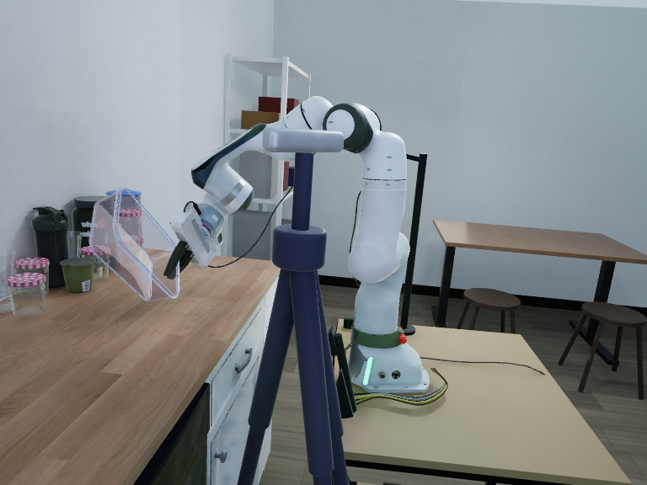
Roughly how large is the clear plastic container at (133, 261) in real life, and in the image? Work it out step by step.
Physical size ≈ 28.9 cm
Edge pixels: (95, 203), (176, 298)
Apparent size = √((176 − 95)² + (298 − 203)²) = 125 px
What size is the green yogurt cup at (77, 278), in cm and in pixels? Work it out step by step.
Physical size ≈ 10.6 cm
Edge pixels: (77, 257), (77, 292)
Apparent size = 292 − 257 = 35 px
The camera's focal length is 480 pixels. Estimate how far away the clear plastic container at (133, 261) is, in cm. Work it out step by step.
Depth = focal length × physical size / apparent size = 480 × 28.9 / 125 = 111.0 cm
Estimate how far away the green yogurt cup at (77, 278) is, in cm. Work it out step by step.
Depth = focal length × physical size / apparent size = 480 × 10.6 / 35 = 145.4 cm
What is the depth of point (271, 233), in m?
3.142
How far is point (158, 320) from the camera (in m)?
1.233
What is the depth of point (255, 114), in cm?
294.4
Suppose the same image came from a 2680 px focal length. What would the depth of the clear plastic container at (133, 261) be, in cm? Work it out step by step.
Depth = focal length × physical size / apparent size = 2680 × 28.9 / 125 = 619.6 cm
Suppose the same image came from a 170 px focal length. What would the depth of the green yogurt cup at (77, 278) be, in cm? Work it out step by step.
Depth = focal length × physical size / apparent size = 170 × 10.6 / 35 = 51.5 cm
